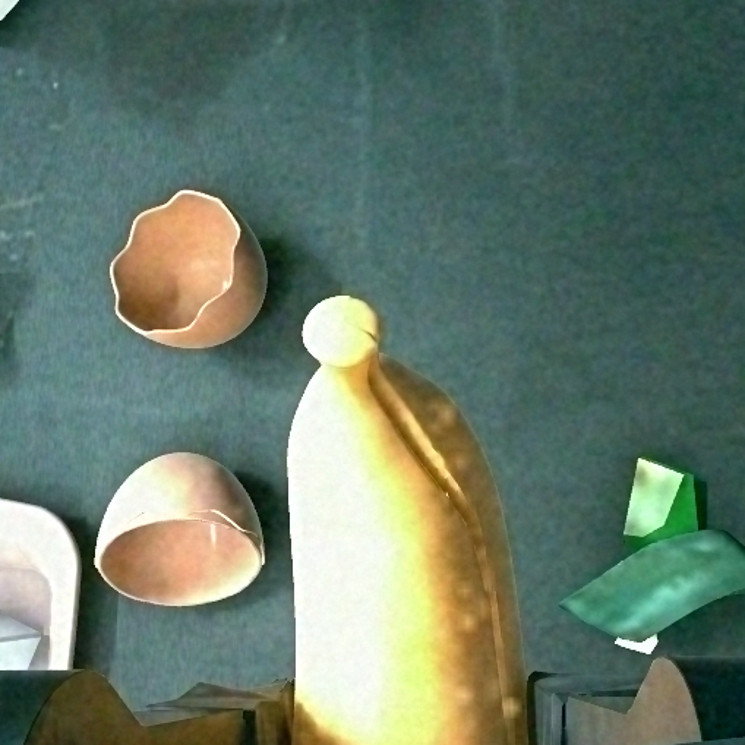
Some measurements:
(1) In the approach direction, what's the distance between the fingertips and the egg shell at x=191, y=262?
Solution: Along the gripper's pointing direction, the egg shell at x=191, y=262 lies ahead of the fingertips by 138 millimeters.
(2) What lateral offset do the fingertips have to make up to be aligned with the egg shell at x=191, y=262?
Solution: Laterally, the egg shell at x=191, y=262 lies away from the gripper tips by 75 millimeters left.
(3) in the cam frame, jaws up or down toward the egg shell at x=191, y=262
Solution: Seen from the hand camera, aiming at the egg shell at x=191, y=262 calls for a shift up.
